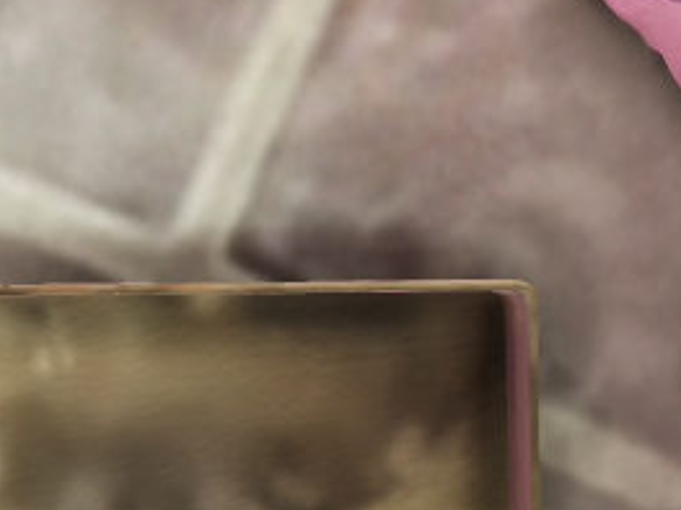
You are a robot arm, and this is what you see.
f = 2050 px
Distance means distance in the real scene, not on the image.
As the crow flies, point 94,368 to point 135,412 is 0.8cm.
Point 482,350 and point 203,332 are 3.6cm apart.
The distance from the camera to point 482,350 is 26.8cm.
